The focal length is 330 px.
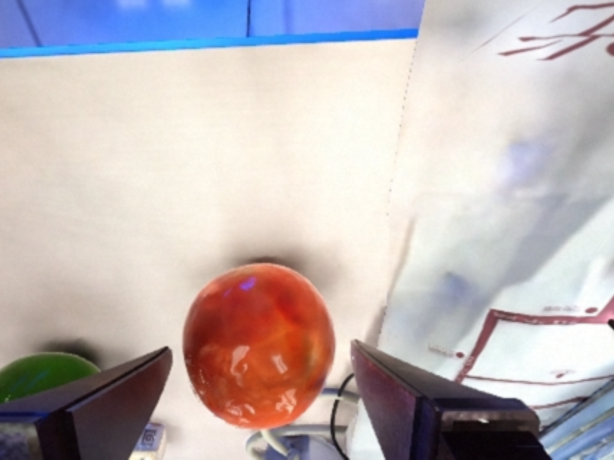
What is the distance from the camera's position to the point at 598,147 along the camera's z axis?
0.119 metres

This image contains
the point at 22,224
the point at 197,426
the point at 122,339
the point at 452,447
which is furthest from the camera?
the point at 197,426

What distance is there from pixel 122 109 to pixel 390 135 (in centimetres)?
11.4

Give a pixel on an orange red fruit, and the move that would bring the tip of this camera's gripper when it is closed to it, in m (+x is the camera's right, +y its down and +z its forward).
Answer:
(262, 383), offset (0.002, 0.001, -0.031)

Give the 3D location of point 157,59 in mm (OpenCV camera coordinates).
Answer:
(-57, -65, 122)

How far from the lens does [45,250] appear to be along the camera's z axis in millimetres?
176

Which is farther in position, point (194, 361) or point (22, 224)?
point (22, 224)

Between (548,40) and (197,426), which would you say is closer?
(548,40)

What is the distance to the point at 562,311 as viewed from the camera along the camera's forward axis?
161 millimetres

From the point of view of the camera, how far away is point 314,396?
14.5 centimetres

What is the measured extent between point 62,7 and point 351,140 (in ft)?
3.033

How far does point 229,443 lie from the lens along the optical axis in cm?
34.0

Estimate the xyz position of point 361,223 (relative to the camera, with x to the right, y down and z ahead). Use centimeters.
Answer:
(2.8, -0.3, 17.2)

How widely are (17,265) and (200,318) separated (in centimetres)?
13.0

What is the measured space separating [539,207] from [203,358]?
0.151 metres

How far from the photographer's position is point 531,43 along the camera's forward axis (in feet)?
0.370

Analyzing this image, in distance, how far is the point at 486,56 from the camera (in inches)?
4.72

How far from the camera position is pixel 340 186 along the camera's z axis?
158 mm
